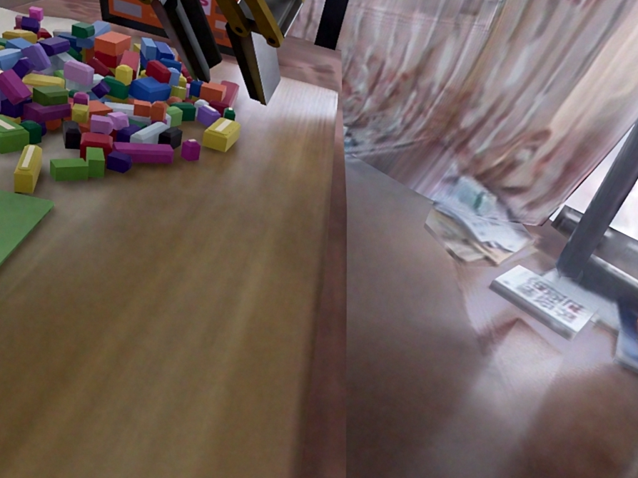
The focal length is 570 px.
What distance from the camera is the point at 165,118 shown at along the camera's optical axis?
38.1 centimetres

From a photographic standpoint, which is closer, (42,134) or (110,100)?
(42,134)

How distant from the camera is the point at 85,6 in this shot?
2.223 feet

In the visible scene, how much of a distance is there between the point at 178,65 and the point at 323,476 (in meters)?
0.341

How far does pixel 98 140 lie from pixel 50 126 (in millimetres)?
45

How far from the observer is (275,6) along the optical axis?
0.949 feet

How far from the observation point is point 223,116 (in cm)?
43.4

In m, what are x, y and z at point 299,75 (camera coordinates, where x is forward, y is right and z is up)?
(0.645, -0.022, 0.182)

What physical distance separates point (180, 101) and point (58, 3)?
348mm

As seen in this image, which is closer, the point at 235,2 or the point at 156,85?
the point at 235,2

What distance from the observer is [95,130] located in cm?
33.2

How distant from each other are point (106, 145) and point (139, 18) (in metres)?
0.366

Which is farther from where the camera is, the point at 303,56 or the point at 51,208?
the point at 303,56

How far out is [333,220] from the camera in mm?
353

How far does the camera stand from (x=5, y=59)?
14.60 inches

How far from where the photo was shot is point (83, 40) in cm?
44.7

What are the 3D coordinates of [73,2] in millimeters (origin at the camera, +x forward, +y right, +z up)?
(677, -284, 274)
